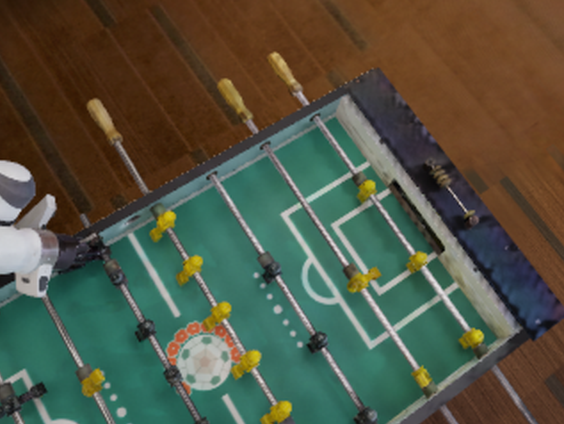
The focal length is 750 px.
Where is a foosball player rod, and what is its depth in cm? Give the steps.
Pixel: (369, 191)
Edge pixels: (314, 117), (482, 354)
Apparent span = √((482 − 314)² + (354 − 117)²) = 291 px
Real span ≈ 67.0 cm
Distance = focal length × real span / apparent span = 750 × 67.0 / 291 = 172.7 cm
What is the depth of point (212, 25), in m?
2.904
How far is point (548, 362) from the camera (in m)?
2.506
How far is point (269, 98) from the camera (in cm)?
279.9
